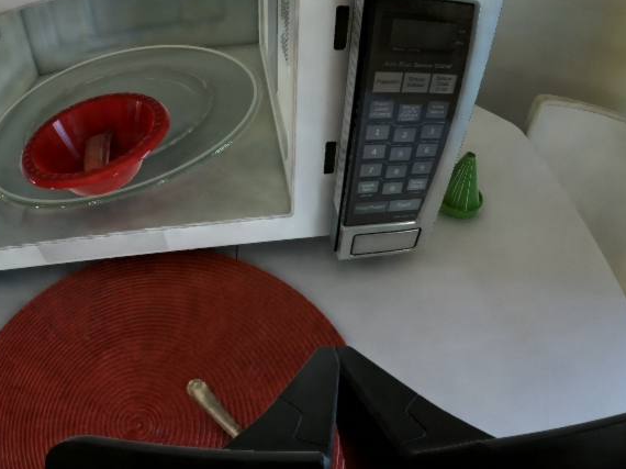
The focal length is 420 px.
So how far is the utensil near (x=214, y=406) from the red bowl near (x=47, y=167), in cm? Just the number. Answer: 26.6
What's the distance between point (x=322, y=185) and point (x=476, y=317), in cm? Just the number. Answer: 19.4
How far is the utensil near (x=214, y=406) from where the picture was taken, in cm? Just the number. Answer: 29.8
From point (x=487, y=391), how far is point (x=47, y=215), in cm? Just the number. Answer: 44.7
